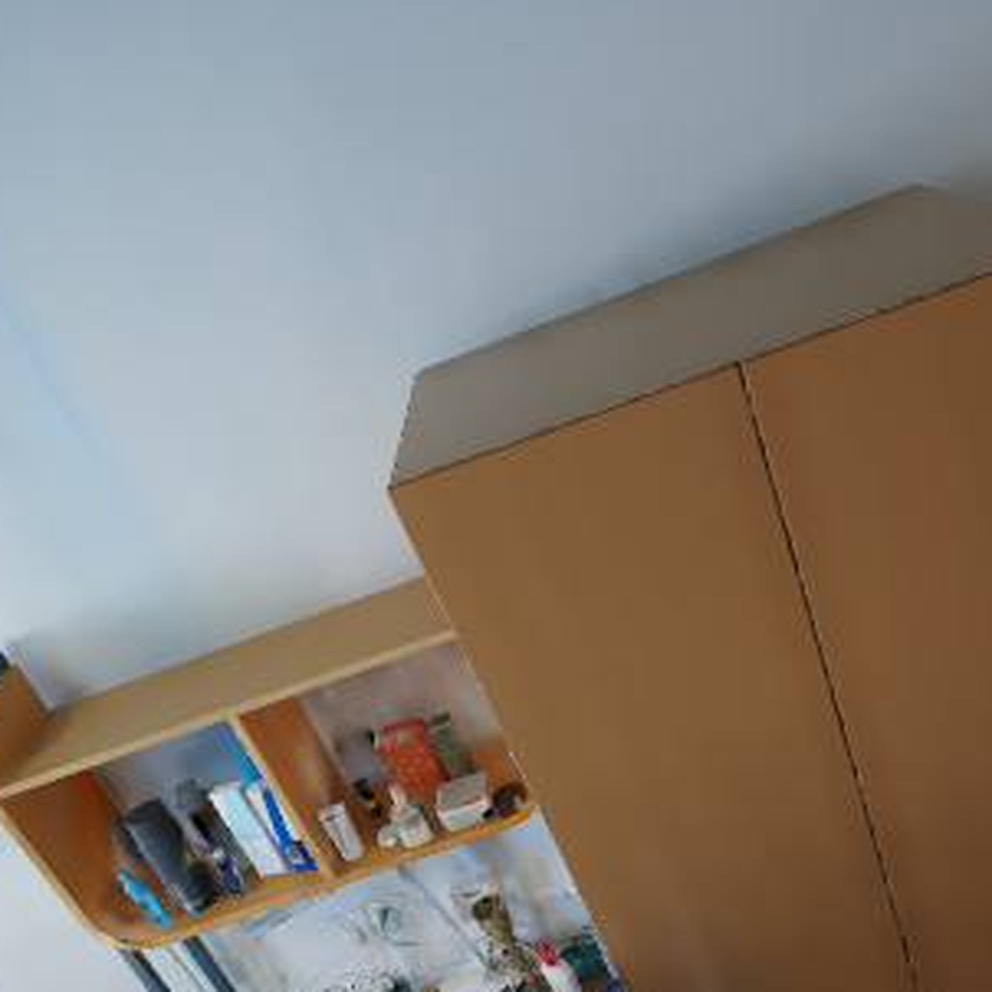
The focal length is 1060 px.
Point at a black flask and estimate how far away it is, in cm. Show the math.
Pixel: (162, 852)
Edges: (138, 805), (210, 909)
Apparent size = √((210 − 138)² + (909 − 805)²) = 126 px
True size ≈ 22.0 cm
Depth = focal length × true size / apparent size = 1060 × 22.0 / 126 = 185.1 cm
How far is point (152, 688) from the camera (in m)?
1.800
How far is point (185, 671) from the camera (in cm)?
181.3
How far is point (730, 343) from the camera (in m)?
1.219
